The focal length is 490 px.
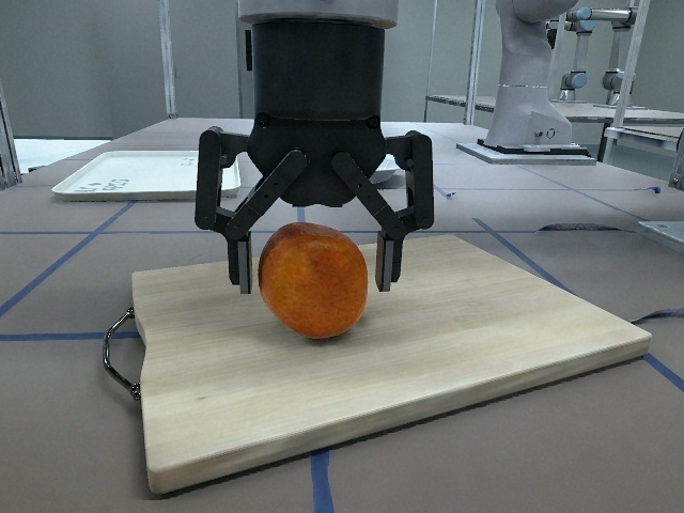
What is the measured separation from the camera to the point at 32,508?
0.213m

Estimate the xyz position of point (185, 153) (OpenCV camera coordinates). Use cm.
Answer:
(-33.6, -22.1, 104.1)

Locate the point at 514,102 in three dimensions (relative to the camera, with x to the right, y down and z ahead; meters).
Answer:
(0.400, -0.358, 1.125)

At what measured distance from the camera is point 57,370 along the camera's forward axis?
1.017 feet

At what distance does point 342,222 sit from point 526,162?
0.638m

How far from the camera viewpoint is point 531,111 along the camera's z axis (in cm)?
111.3

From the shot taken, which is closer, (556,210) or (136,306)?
(136,306)

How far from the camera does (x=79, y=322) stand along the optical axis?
36.9cm

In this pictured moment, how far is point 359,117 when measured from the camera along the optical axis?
265 millimetres

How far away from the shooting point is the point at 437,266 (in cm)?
44.7

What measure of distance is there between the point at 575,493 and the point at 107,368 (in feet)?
0.853

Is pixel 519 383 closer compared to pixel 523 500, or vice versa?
pixel 523 500

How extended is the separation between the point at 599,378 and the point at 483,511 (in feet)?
0.487

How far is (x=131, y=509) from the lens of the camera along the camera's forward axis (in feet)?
0.703

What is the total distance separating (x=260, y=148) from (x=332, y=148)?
0.139ft

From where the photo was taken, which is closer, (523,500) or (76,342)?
(523,500)

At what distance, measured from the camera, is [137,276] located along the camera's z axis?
1.335ft
